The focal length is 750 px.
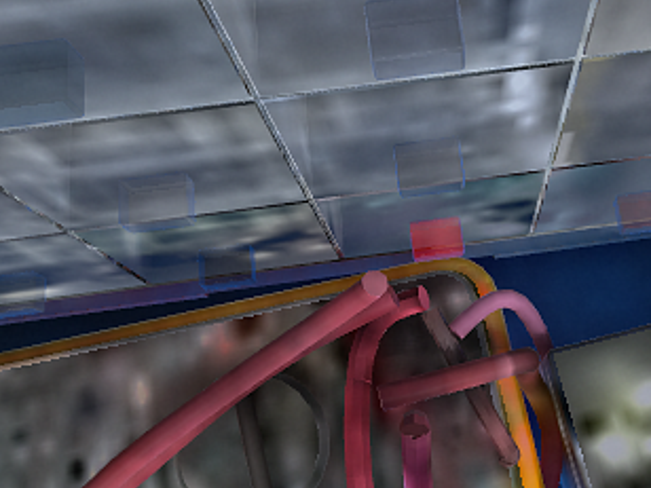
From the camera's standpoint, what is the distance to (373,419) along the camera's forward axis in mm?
204

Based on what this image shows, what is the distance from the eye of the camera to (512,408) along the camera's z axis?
201 mm

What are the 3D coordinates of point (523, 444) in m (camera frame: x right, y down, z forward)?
(0.055, 0.056, 0.198)

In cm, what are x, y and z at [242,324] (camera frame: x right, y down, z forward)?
(-2.2, 2.3, 22.0)

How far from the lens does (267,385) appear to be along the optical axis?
0.21 meters

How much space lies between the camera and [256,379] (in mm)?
191

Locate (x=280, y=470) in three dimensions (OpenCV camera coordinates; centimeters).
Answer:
(-1.1, 6.0, 20.1)

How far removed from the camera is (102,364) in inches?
8.86

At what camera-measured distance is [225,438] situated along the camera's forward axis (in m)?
0.21

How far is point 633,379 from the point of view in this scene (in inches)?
7.40

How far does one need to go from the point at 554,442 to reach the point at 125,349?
12.5 cm

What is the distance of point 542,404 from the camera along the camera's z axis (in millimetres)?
203

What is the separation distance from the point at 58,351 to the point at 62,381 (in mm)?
11

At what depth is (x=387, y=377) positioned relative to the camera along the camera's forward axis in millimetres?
207
